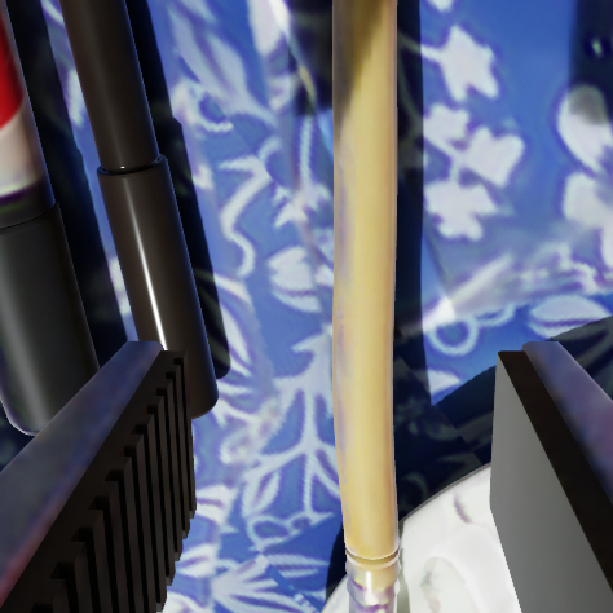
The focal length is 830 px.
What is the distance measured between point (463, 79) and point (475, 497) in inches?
2.81

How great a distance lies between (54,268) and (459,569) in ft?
0.316

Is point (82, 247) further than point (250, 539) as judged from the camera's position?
No

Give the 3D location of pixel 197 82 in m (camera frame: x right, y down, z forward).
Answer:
(-0.018, -0.037, 0.137)

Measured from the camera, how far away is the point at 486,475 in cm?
14.3

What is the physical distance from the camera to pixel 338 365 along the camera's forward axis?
136mm

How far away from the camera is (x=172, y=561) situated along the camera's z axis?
0.287 feet

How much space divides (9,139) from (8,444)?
71 mm

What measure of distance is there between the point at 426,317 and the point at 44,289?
6.7cm

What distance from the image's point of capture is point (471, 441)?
16.7cm

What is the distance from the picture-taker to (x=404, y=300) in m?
0.152

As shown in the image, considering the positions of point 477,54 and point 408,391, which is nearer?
point 477,54

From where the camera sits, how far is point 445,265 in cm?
14.9

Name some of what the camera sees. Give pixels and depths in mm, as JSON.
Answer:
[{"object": "thin black marker", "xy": [102, 17], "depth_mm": 123}, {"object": "slim black cylinder", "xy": [176, 326], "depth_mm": 146}, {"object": "paintbrush", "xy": [373, 391], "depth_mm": 135}]

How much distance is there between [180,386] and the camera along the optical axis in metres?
0.091

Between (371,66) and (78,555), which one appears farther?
(371,66)

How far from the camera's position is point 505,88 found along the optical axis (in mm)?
135

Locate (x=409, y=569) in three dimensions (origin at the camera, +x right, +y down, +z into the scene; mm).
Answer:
(19, 49, 155)
